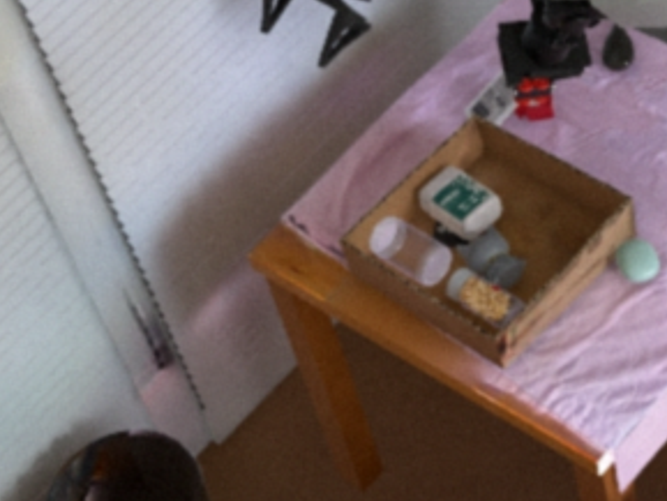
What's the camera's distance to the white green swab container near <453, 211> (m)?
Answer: 2.43 m
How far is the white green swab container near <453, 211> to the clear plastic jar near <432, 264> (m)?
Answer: 0.07 m
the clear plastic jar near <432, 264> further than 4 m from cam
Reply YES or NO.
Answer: NO
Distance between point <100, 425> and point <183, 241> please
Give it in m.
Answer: 0.30 m
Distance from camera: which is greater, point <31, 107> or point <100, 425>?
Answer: point <100, 425>
